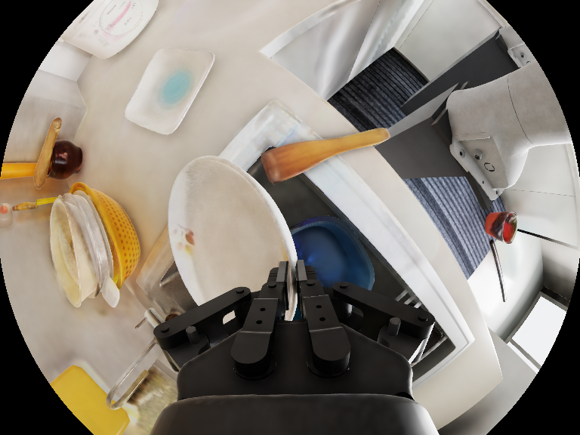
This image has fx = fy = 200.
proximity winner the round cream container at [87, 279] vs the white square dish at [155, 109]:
the round cream container
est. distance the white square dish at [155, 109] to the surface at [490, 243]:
80.1 inches
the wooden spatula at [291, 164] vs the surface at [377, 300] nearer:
the surface at [377, 300]
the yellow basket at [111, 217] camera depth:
9.8 inches
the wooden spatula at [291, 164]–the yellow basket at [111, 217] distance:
12.5 inches
